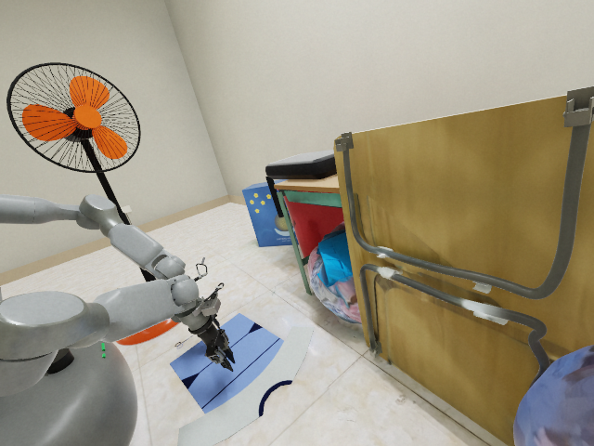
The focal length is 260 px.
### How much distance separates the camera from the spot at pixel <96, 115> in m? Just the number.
1.031

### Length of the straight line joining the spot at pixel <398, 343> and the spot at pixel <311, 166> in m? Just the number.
0.594

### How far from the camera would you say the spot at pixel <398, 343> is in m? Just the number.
0.713

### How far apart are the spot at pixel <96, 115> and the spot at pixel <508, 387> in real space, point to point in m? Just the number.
1.503

